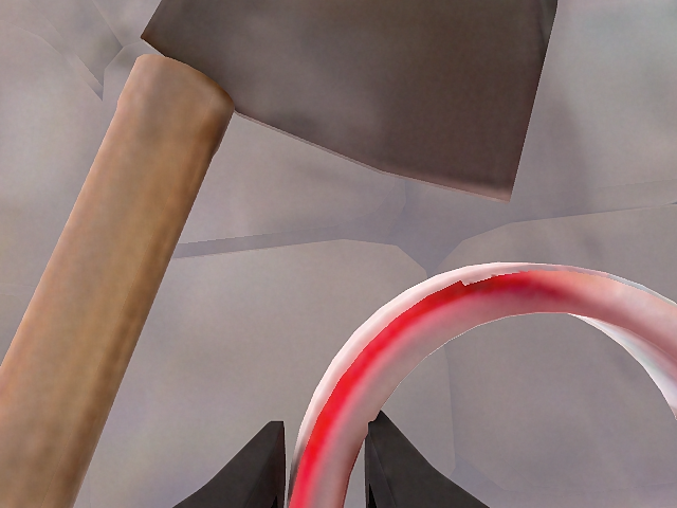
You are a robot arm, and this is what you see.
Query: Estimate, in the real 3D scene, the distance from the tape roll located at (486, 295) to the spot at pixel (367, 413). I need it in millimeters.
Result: 32mm
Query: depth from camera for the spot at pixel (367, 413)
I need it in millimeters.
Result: 103mm
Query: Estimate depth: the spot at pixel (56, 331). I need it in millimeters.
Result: 126mm
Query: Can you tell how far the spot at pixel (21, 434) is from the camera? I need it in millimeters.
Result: 122mm
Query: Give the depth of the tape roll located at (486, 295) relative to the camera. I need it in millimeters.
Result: 110mm
